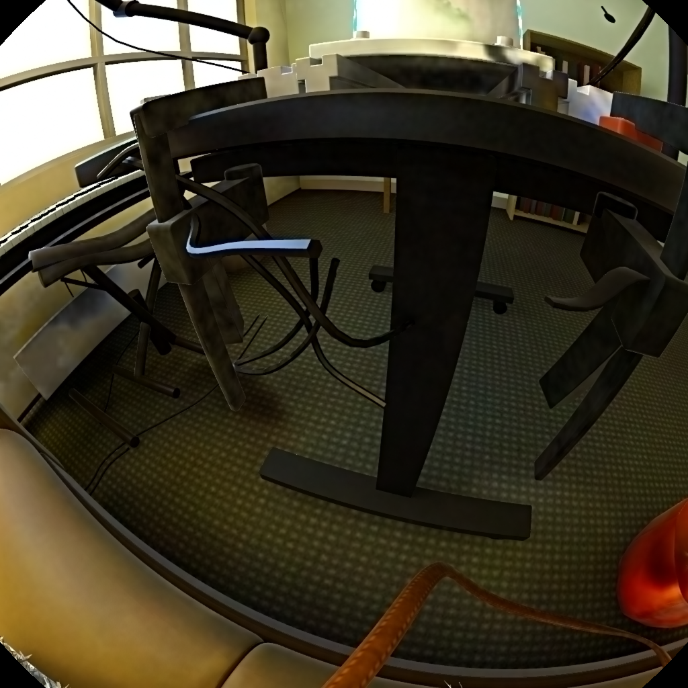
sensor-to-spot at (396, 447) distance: 18.1in
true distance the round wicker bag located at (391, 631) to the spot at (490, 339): 44.2in
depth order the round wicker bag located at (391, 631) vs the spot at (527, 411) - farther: the spot at (527, 411)
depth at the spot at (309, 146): 9.1in
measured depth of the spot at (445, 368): 12.8in
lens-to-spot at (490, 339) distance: 42.0in
